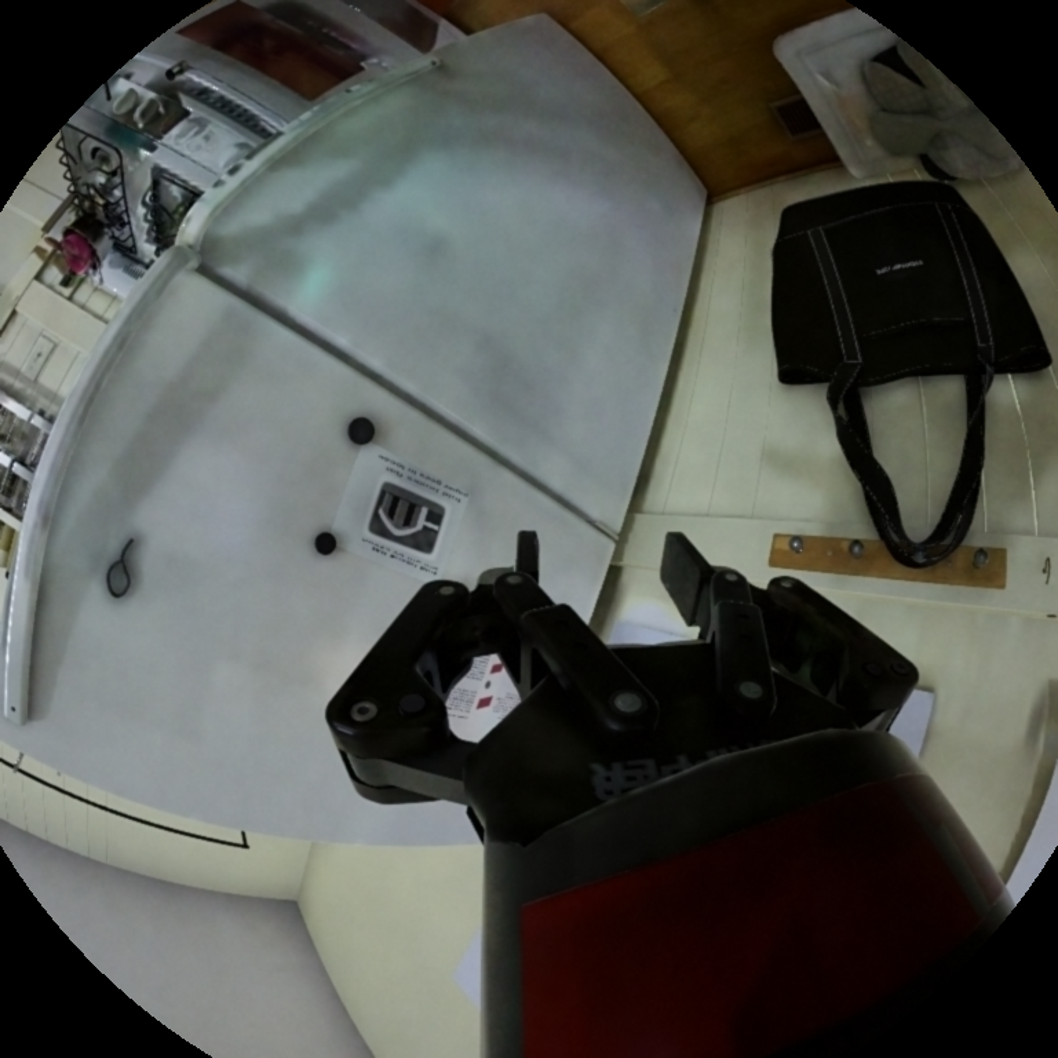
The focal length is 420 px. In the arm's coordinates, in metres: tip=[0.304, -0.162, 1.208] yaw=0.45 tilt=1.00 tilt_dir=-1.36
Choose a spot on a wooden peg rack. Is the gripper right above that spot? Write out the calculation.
Wooden peg rack: pixel (827, 551)
Going straight down, the gripper lands at: (726, 47)
Error right in the picture ≈ 0.306 m
Error up in the picture ≈ -0.249 m
Picture right, in the arm's axes = (cos(yaw), sin(yaw)) = (cos(0.45), sin(0.45)) = (0.900, 0.435)
Picture up, in the arm's axes = (-sin(yaw), cos(yaw)) = (-0.435, 0.900)
Move = error right × picture right + error up × picture up = 0.306 × (0.900, 0.435) + (-0.249) × (-0.435, 0.900) = (0.384, -0.091) m
New position = tip + move = (0.304, -0.162) + (0.384, -0.091) = (0.688, -0.253) m
Length of the move = √(0.384² + (-0.091)²) = 0.395 m
Lined up (within 0.02 m)? 0.395 ≥ 0.02, so no
